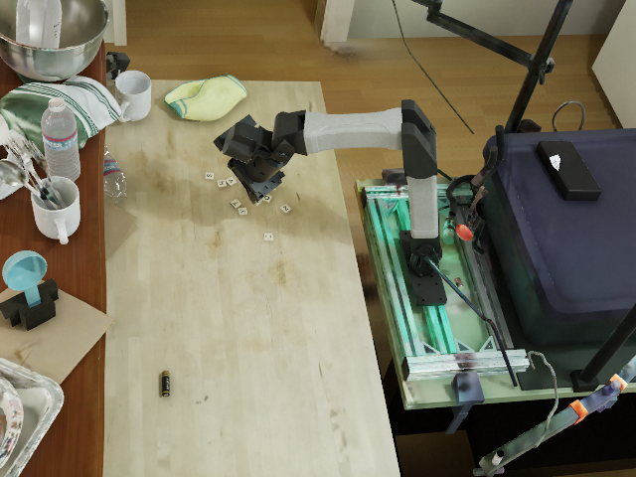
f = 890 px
Query: The yellow pencil case at [211, 92] — real length?
Result: 0.19 m.
Query: How long is the power brick at [581, 184], measured along its longest visible side?
Result: 0.16 m.
Query: Estimate the power brick at [581, 184]'s real width, not how big it looks in the image.
Result: 0.08 m.
